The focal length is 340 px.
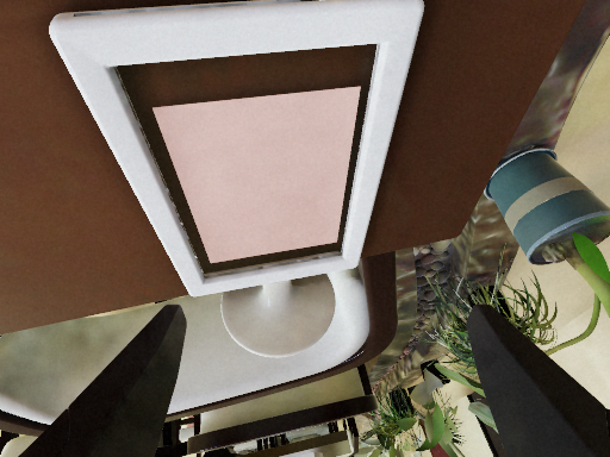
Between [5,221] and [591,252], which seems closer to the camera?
[5,221]

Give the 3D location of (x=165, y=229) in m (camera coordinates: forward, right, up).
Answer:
(0.173, -0.070, 0.000)

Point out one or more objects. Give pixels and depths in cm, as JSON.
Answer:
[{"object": "potted plant", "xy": [536, 196], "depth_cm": 95.4}, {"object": "white sign holder", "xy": [284, 108], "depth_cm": 13.8}, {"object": "spider plant", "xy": [478, 294], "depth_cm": 175.7}]

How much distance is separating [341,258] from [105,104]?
0.16 m

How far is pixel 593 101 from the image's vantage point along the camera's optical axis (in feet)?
4.01

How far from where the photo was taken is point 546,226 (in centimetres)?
91.3

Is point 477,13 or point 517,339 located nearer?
point 517,339

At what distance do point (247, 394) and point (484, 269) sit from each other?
150.2 cm

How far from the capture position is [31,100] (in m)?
0.12

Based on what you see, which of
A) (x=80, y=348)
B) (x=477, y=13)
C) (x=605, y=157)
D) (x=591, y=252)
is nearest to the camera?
(x=477, y=13)

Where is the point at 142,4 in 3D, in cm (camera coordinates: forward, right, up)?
(10.6, -5.0, 6.9)

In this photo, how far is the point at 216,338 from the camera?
575mm

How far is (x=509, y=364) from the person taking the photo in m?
0.09

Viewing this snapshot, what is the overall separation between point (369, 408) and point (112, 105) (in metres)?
1.10

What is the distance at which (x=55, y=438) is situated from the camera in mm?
66

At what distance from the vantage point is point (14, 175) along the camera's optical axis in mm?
143

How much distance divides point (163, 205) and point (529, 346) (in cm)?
14.8

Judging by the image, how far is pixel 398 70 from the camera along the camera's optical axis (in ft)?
0.43
